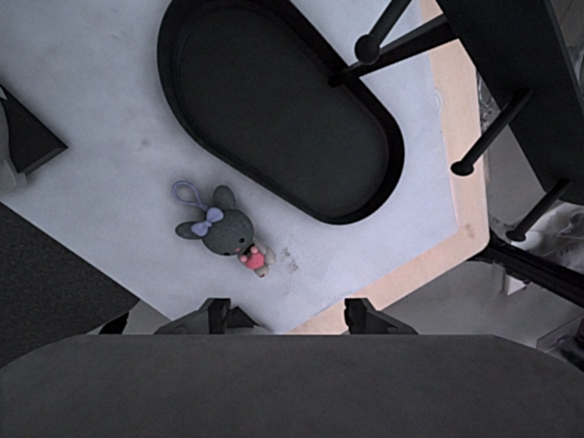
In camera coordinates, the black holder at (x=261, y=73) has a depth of 0.209 metres.
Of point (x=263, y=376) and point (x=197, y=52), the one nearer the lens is point (x=263, y=376).
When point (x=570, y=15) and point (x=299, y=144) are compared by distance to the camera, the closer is point (x=299, y=144).
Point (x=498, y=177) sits 1.160 metres from the camera.
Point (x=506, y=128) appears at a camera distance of 1.041 metres.
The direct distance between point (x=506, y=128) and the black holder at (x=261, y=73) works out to 1.483 metres.
